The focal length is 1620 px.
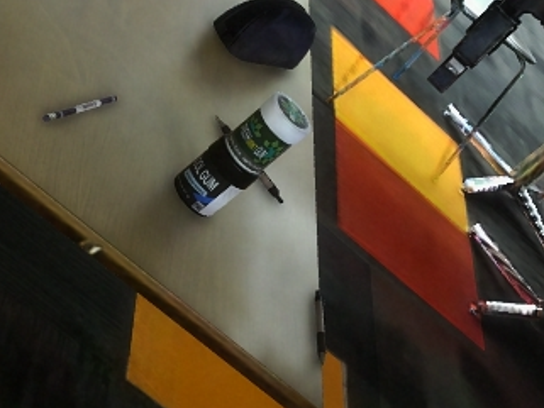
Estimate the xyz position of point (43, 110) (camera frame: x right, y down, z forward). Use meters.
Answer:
(-0.245, -0.100, 1.742)

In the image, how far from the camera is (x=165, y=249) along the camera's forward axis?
5.753 ft

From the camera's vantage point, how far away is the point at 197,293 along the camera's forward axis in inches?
68.74

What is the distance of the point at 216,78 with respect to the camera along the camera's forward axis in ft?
7.107

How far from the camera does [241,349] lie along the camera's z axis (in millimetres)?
1744

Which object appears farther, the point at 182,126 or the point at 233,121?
the point at 233,121

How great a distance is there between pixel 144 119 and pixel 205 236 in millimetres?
172

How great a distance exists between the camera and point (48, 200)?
164.2 cm

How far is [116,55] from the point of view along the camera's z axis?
1973 millimetres

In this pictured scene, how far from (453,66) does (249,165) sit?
0.340 meters

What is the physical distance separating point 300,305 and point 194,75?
0.373 m

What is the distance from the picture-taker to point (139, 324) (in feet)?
10.339

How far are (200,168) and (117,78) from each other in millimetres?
174

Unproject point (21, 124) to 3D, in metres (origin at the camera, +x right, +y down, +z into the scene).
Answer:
(-0.260, -0.083, 1.687)

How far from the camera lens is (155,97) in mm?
1981

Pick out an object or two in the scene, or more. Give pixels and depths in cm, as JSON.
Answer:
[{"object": "dark pouch", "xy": [253, 34], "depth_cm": 225.9}, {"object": "round jar", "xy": [255, 148], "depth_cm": 181.7}]
